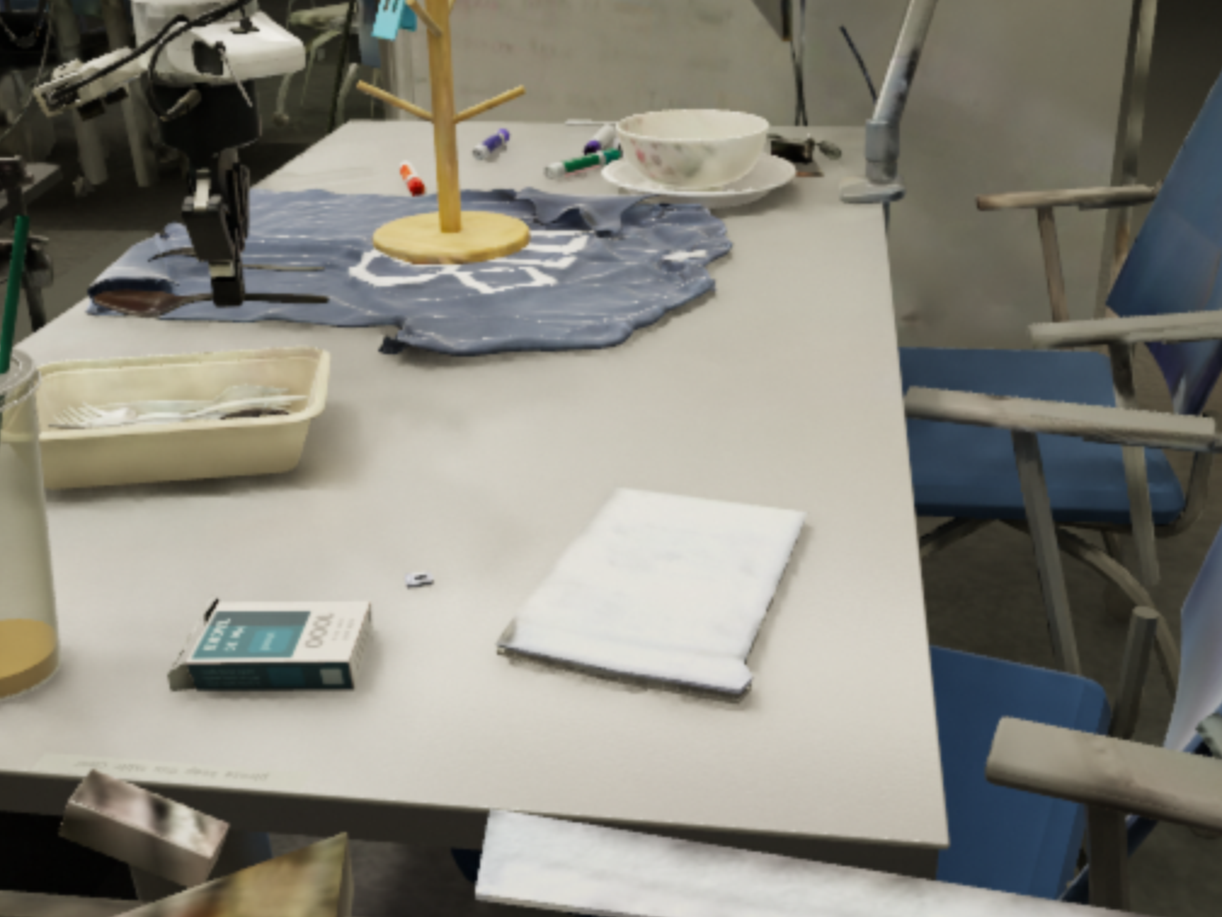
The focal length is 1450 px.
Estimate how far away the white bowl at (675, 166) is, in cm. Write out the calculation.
Actual size ≈ 15.6 cm
Edge pixels: (623, 150), (760, 150)
Size in pixels = 760 − 623 = 137 px
Depth = focal length × actual size ÷ size in pixels = 1450 × 15.6 ÷ 137 = 165.1 cm
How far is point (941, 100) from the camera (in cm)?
254.6
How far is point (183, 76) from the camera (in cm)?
104.0
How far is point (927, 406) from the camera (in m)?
1.286
